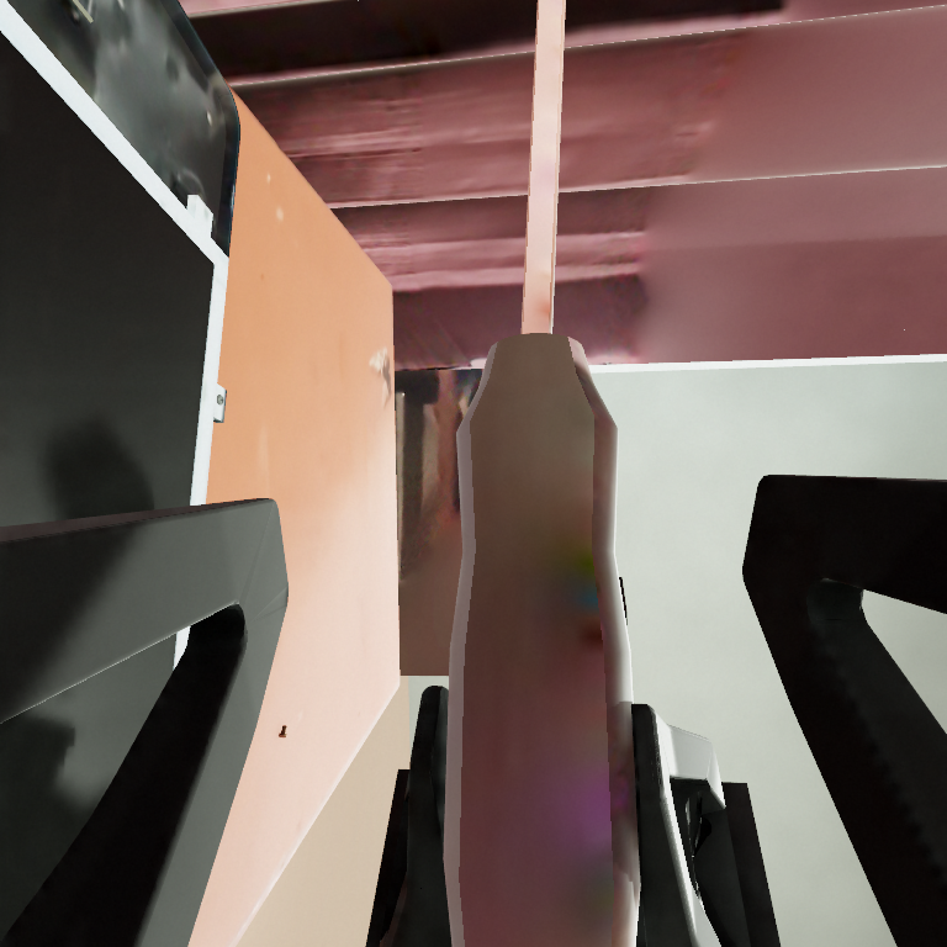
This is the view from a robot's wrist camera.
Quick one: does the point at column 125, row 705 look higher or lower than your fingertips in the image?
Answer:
lower
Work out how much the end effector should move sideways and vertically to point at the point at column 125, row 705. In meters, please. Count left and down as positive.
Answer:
0.11, 0.10
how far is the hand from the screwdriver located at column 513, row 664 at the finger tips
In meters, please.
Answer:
0.03
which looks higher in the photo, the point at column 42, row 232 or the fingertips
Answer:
the point at column 42, row 232
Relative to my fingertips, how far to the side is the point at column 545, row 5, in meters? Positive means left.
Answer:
-0.01
